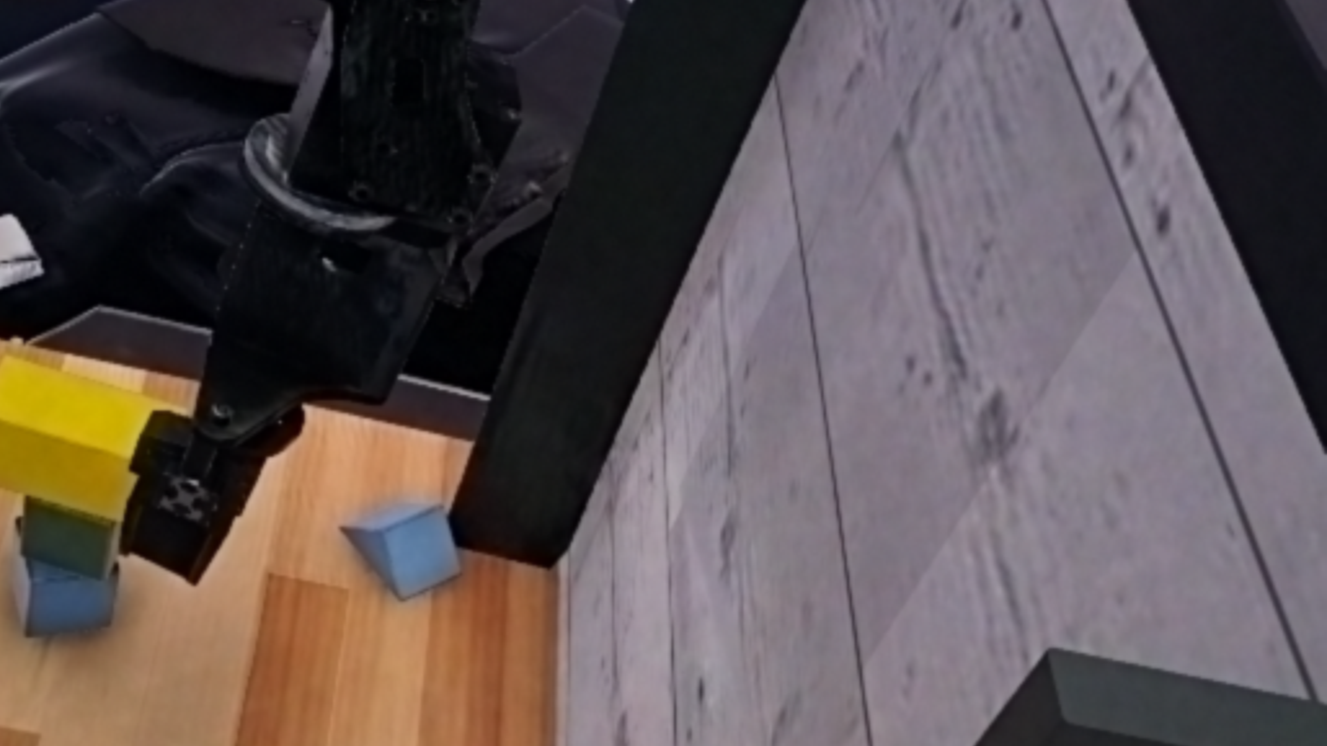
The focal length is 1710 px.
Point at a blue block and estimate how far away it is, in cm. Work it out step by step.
Pixel: (414, 530)
Endpoints: (369, 564), (451, 529)
Apparent size = √((451 − 369)² + (564 − 529)²) = 89 px
Real size ≈ 3.2 cm
Depth = focal length × real size ÷ apparent size = 1710 × 3.2 ÷ 89 = 61.5 cm
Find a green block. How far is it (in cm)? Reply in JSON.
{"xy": [45, 525], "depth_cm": 53.1}
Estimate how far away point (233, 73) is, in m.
0.790
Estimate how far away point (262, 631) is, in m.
0.586
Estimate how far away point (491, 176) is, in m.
0.373
